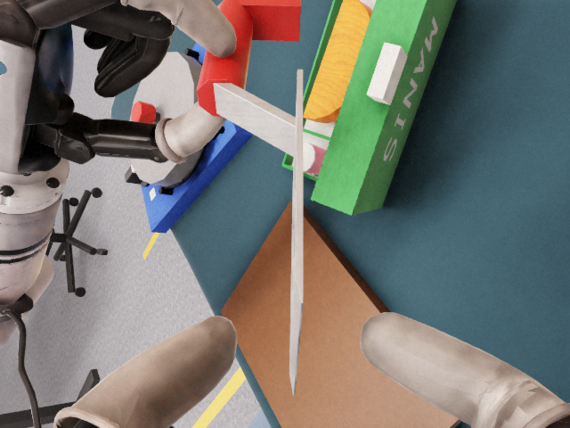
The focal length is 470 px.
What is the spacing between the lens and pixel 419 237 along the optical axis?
0.36m

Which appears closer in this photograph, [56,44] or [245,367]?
[56,44]

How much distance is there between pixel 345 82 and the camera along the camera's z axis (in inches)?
15.28

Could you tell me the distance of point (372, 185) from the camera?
323 mm

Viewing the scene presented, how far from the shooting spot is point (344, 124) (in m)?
0.30

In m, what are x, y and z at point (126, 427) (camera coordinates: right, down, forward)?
(-0.030, 0.041, 0.089)

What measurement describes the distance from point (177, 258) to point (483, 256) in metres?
1.82

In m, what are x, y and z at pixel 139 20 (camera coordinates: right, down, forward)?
(-0.060, -0.080, 0.195)

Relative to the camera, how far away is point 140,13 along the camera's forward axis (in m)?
0.19

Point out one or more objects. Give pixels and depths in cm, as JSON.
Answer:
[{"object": "turner", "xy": [220, 77], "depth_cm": 18.2}]

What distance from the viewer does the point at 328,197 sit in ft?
1.00

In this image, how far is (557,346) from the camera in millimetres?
284

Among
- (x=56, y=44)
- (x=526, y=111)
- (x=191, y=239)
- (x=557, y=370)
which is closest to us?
(x=56, y=44)

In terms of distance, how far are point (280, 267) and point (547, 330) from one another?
23.0 cm

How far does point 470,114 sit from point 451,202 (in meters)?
0.07

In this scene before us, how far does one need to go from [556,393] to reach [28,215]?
0.33 meters

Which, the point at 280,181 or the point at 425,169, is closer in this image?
the point at 425,169

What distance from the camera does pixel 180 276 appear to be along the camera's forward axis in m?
2.00
